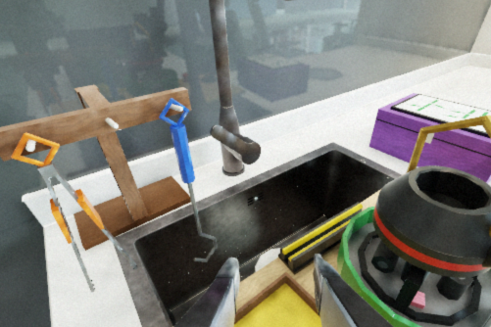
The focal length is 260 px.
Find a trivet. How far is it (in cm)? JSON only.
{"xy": [409, 290], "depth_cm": 22.0}
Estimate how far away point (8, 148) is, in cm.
21.3
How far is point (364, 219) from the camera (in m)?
0.318
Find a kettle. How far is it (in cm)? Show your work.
Location: (456, 232)
Edge pixels: (441, 124), (468, 276)
Apparent size = sqrt((468 - 441)^2 + (276 - 124)^2) = 154 px
Physical size ≈ 11.9 cm
Distance from the camera = focal length * physical size / apparent size = 260 * 11.9 / 154 = 20.1 cm
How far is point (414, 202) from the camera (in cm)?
20.5
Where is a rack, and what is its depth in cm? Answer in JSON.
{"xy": [173, 196], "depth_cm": 46.0}
